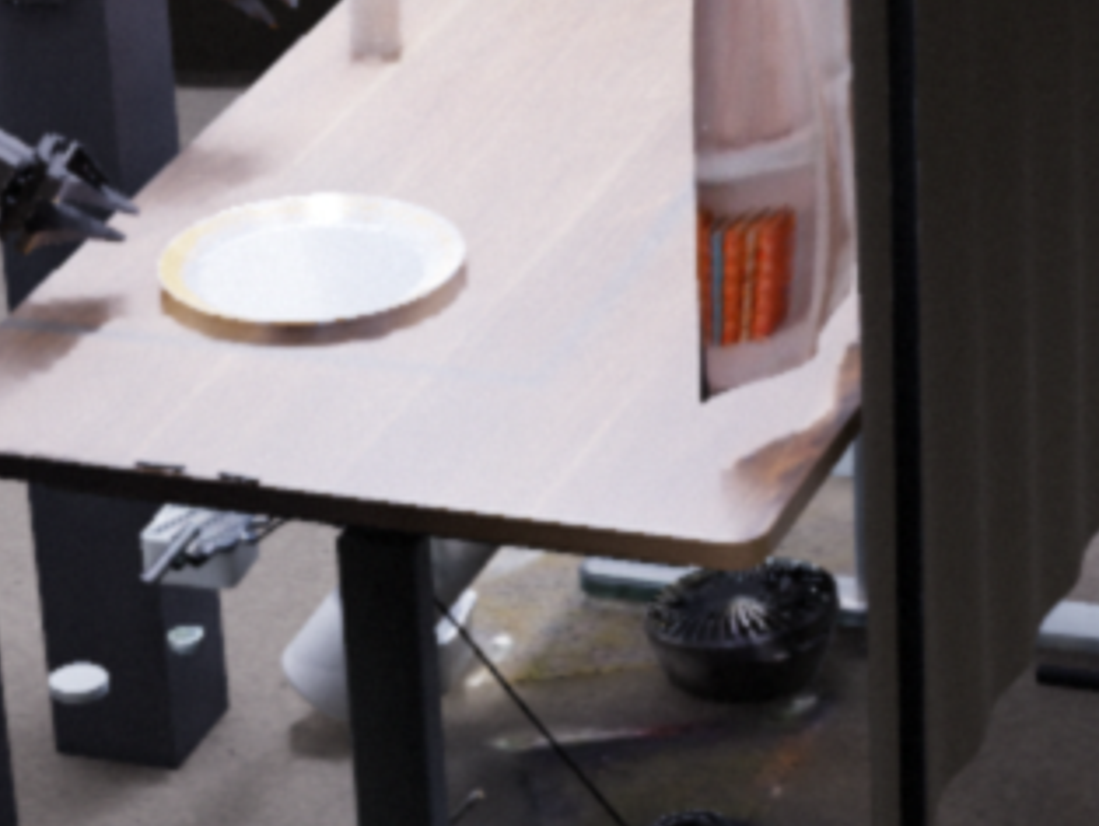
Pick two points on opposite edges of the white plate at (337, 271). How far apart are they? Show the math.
Actual span: about 25.9 cm
Edge pixels: (158, 260), (461, 260)
Apparent span = 461 - 158 = 303 px
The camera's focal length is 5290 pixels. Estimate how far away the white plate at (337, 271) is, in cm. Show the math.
Distance from the camera = focal length * actual span / apparent span = 5290 * 25.9 / 303 = 452.2 cm
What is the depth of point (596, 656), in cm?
567.9
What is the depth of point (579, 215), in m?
4.555
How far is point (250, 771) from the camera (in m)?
5.512
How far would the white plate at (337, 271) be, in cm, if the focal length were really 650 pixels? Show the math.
Distance from the camera = focal length * actual span / apparent span = 650 * 25.9 / 303 = 55.6 cm
